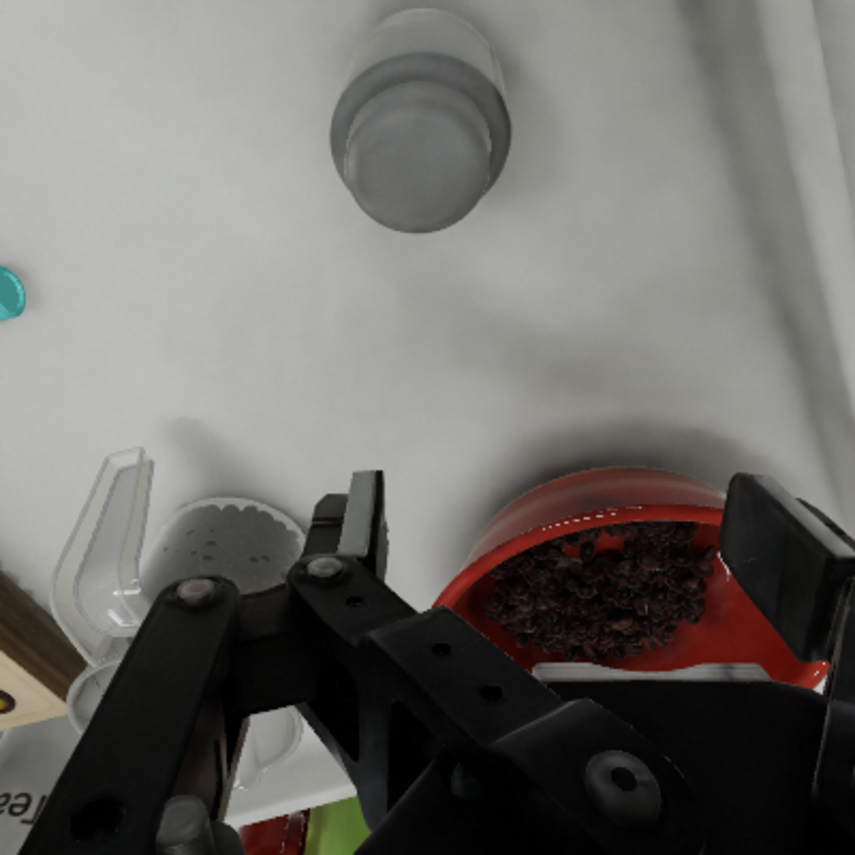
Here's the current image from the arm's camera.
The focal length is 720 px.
the grey small bottle seen at 411,144 L/R of the gripper: Left.
wrist-cam TCP alignment to the spot at pixel 627,137: Right: 3 cm, up: 8 cm.
the grey small bottle seen at 411,144 forward offset from the gripper tips along the gripper's pointing direction: 1 cm.
